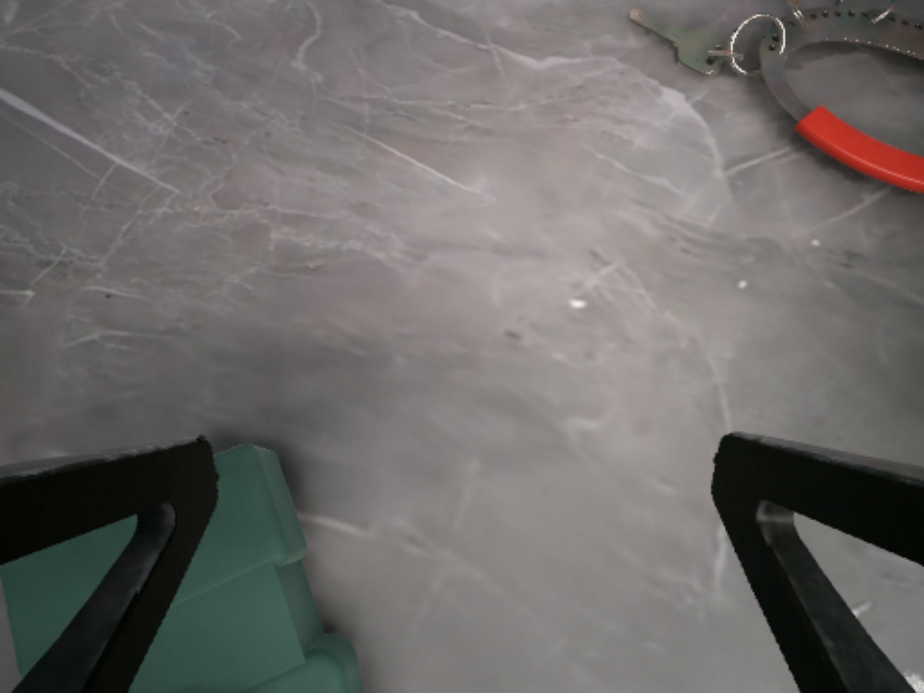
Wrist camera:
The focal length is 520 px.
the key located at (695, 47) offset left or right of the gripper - right by 4.3 in
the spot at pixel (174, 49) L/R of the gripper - left
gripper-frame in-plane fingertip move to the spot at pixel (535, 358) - right by 1.1 in, then down by 0.6 in
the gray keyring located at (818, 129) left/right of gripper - right
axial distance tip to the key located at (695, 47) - 7.6 in
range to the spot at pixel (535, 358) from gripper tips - 4.5 in
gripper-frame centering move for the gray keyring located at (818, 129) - right by 6.0 in, then up by 2.8 in
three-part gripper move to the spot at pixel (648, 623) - right by 2.5 in, then down by 3.7 in, then forward by 2.2 in
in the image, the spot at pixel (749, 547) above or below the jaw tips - below
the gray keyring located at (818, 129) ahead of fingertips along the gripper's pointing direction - 6.1 in
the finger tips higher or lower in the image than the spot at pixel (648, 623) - higher
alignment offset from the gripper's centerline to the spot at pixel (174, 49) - left by 5.3 in, then up by 4.3 in
